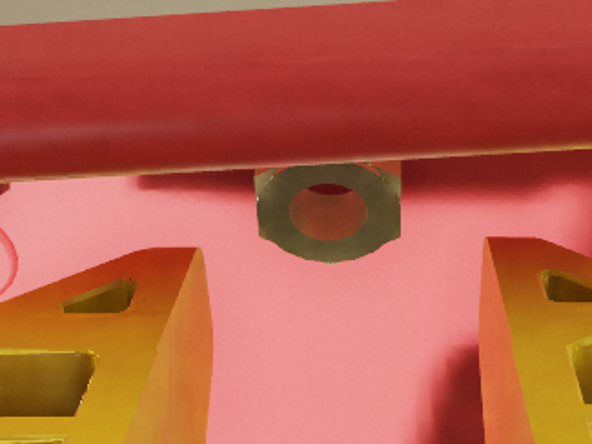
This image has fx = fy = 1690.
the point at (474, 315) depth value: 0.174 meters
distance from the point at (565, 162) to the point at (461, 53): 0.052 meters
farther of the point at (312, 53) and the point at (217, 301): the point at (217, 301)
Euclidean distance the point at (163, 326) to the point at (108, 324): 0.004 meters
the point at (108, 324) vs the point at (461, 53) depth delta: 0.021 meters
